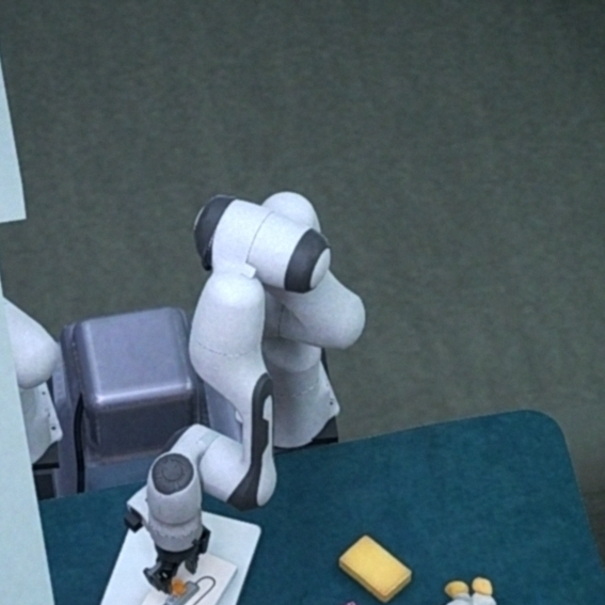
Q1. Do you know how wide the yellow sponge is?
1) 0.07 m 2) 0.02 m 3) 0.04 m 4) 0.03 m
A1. 1

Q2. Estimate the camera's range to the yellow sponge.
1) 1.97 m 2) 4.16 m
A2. 2

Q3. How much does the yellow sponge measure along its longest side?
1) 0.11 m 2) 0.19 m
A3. 1

